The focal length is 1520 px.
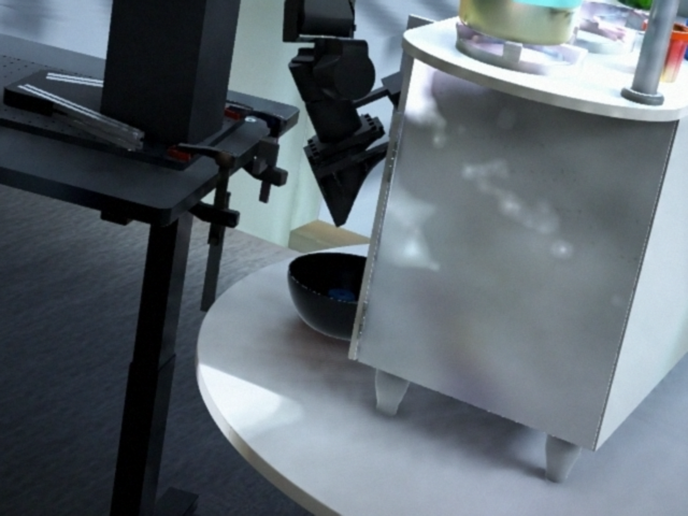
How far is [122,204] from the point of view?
2007 millimetres

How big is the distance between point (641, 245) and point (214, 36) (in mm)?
858

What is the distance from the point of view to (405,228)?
1.654 metres

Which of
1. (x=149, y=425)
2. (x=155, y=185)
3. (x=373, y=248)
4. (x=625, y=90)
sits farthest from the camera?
(x=149, y=425)

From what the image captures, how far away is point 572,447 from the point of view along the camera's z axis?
1.648m

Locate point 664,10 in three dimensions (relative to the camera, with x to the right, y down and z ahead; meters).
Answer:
(0.304, -0.234, 1.434)

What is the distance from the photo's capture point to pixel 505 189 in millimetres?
1587

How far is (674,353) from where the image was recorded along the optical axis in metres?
1.845

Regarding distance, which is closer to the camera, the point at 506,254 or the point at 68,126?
the point at 506,254

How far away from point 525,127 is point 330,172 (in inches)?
13.22

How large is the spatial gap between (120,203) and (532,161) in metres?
0.660

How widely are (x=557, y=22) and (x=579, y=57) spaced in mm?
47

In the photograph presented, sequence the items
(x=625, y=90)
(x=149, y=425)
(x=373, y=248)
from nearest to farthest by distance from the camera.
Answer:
(x=625, y=90), (x=373, y=248), (x=149, y=425)

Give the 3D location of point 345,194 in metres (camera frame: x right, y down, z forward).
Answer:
(0.002, -0.078, 1.857)

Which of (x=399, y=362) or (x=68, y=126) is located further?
(x=68, y=126)

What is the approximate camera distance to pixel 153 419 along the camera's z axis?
7.882 feet

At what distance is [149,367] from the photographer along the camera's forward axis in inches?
93.23

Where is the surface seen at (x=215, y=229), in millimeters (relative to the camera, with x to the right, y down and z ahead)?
(-185, -41, 2186)

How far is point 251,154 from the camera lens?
230.9 centimetres

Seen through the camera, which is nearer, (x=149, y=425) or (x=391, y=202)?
(x=391, y=202)

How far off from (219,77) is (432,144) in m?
0.699

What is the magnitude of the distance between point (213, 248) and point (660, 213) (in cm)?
84.2

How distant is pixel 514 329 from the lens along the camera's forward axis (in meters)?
1.622
